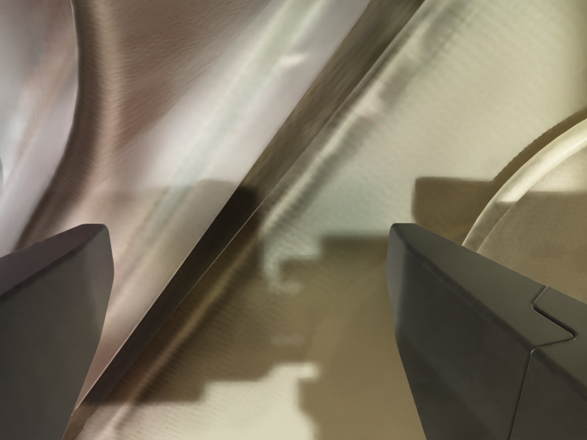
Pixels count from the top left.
1. What's the distance to the surface at (54, 167) from the camera position (cm)? Format: JSON
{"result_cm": 18.5}
2. I want the depth gap: how far behind the surface at (472, 270) is the surface at (274, 97) (cm)? Format: JSON
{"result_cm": 6.9}
3. What's the depth to the surface at (63, 0) (cm)? Format: JSON
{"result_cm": 26.5}
4. Could you tell me how far apart the surface at (32, 250) and the surface at (472, 270) really are (cm)? Format: JSON
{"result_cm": 5.8}
5. Find which of the surface at (234, 49) and the surface at (32, 250) lies farther from the camera. Format: JSON
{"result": "surface at (234, 49)"}
